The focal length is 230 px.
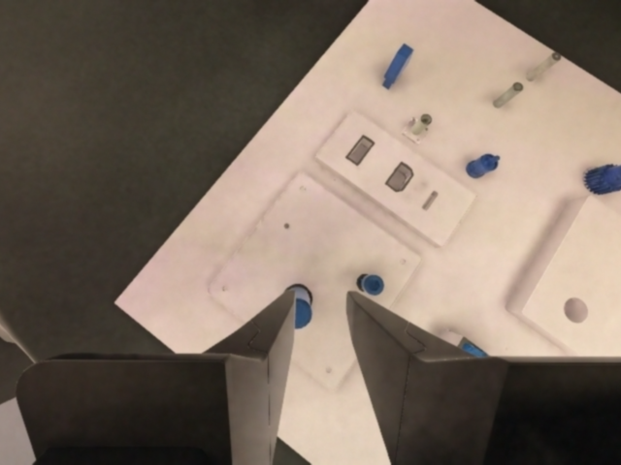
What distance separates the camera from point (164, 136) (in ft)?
0.605

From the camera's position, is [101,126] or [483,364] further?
[101,126]

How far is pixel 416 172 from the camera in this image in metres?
0.173

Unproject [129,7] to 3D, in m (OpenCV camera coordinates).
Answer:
(-0.161, -0.202, 0.198)

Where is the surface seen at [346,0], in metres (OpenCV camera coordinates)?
(0.034, -0.215, 0.209)

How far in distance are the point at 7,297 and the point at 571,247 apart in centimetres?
41.3

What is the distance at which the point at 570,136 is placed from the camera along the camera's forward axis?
192mm

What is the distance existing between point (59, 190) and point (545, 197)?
1.268 feet

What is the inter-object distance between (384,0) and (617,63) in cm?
22.2

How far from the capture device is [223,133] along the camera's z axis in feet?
0.613

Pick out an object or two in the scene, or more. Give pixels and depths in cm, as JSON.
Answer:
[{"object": "blue block", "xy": [389, 75], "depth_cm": 17.8}]

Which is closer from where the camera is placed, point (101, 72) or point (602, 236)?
point (602, 236)

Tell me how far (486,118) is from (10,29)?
415 millimetres

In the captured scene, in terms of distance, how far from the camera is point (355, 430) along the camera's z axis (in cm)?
15.6

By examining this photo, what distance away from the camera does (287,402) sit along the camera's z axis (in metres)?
0.156

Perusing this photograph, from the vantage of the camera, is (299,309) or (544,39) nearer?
(299,309)

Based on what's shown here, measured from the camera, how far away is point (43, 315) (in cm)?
16.3

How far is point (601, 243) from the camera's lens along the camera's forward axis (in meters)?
0.167
